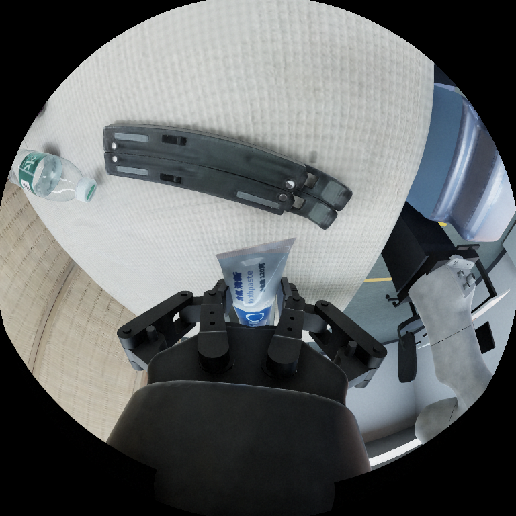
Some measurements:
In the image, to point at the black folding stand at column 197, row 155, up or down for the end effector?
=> up
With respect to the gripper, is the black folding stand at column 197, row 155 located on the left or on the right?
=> left
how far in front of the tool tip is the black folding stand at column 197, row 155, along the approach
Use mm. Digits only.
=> 16
